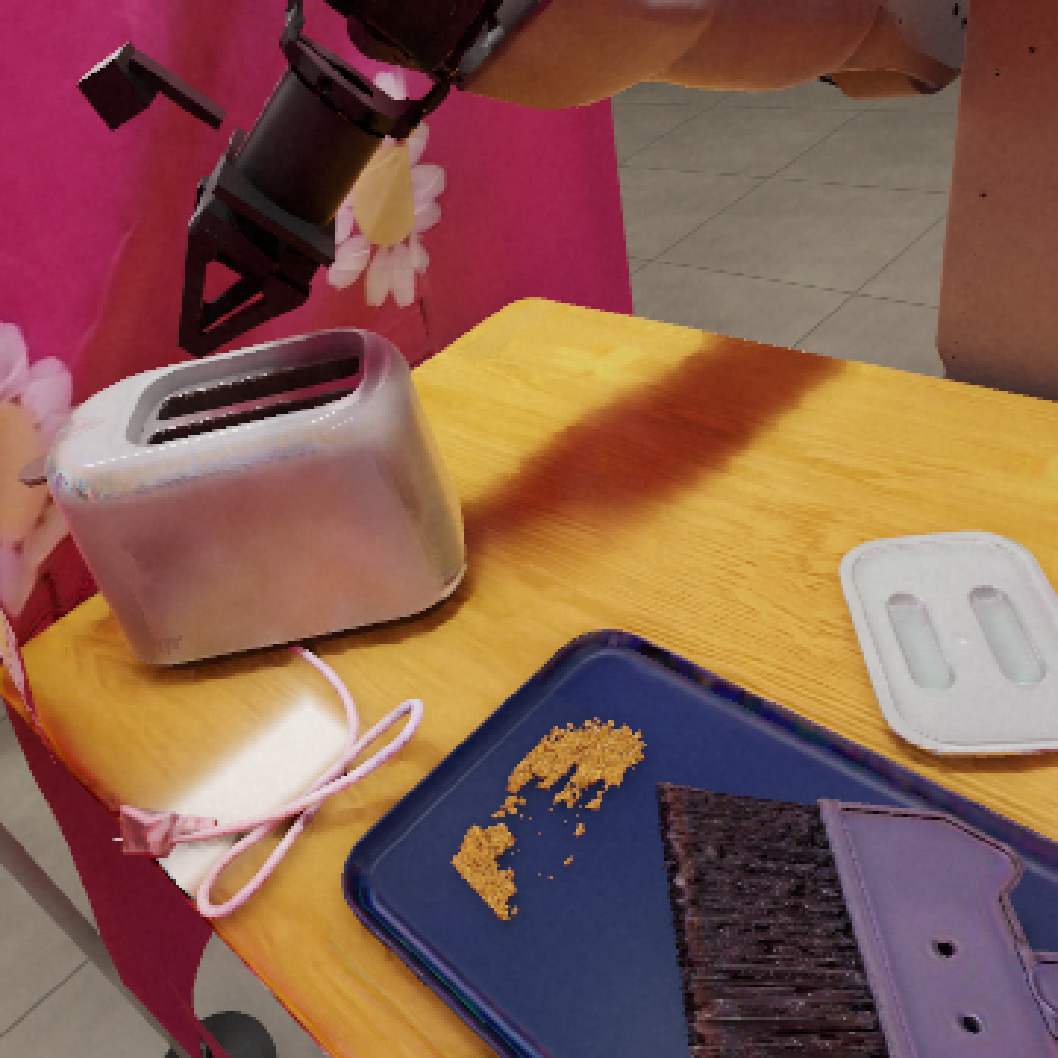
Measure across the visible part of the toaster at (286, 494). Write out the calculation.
Real size ≈ 22.6 cm
Edge pixels: (77, 545), (443, 457)
Size in the image = √((443 − 77)² + (545 − 457)²) = 376 px
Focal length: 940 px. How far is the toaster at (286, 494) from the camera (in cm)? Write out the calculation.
Depth = focal length × real size / size in the image = 940 × 22.6 / 376 = 56.5 cm
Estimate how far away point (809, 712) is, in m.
0.49
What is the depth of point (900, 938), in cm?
33.5
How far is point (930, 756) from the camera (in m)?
0.45
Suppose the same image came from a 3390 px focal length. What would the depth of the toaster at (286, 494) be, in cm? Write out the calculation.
Depth = focal length × real size / size in the image = 3390 × 22.6 / 376 = 203.8 cm
